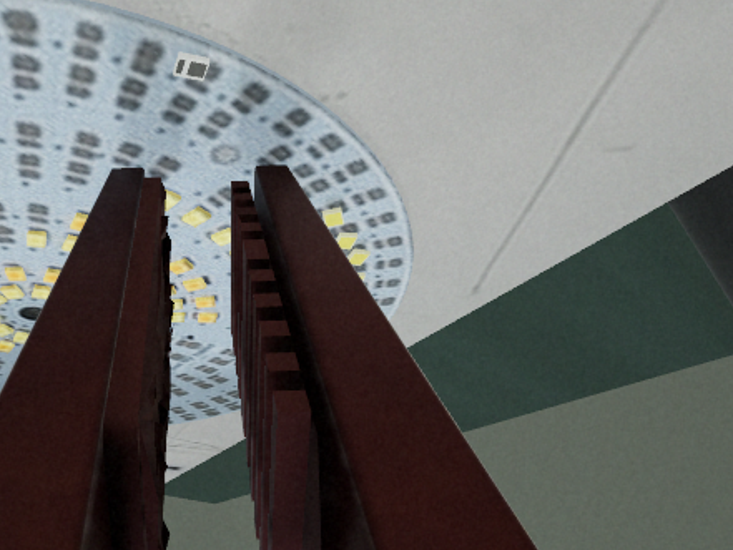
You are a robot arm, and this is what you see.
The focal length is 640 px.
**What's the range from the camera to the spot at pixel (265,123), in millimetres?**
80 mm

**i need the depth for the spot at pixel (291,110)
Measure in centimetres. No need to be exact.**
8 cm

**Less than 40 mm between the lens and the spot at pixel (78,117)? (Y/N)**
N

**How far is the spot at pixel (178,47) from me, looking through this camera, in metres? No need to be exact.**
0.07 m

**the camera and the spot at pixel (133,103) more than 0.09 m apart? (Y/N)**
N

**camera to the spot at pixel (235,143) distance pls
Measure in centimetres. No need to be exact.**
8 cm

